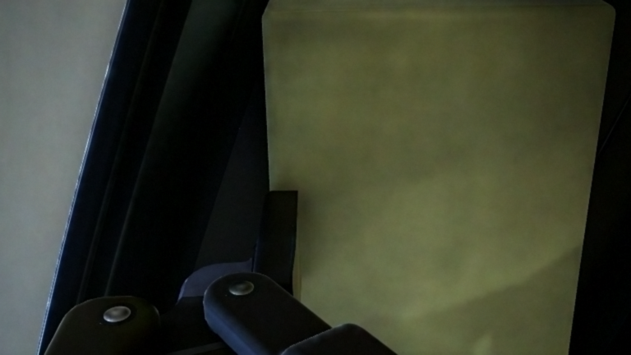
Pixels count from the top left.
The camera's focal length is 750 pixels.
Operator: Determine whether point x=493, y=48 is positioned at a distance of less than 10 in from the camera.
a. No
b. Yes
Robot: b
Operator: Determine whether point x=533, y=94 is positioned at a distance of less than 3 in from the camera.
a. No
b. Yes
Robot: a
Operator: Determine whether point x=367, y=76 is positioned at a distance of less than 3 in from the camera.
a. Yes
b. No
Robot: b
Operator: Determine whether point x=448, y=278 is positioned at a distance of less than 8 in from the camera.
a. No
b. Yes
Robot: b
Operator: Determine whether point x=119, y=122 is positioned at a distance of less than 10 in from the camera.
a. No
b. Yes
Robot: b
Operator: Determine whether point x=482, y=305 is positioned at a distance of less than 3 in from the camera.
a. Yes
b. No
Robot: b
